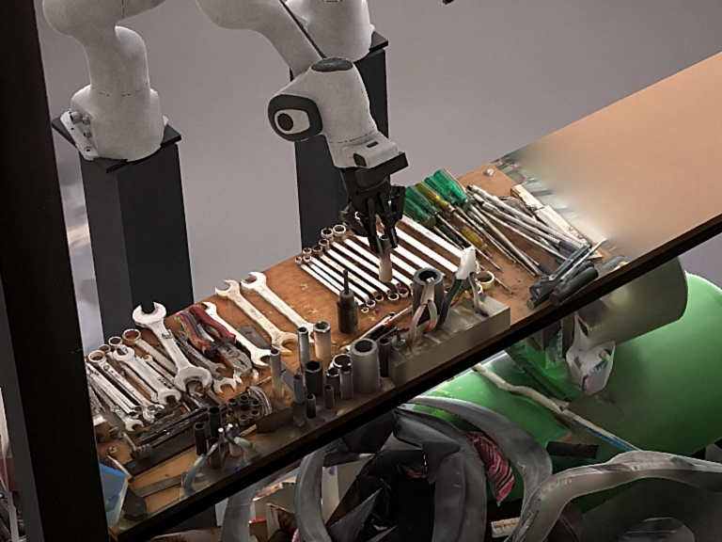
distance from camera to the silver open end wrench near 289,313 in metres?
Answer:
~4.48 m
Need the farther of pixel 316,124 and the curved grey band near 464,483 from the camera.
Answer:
the curved grey band near 464,483
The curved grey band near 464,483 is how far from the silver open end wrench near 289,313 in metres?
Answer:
~0.72 m
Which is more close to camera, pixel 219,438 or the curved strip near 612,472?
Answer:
pixel 219,438
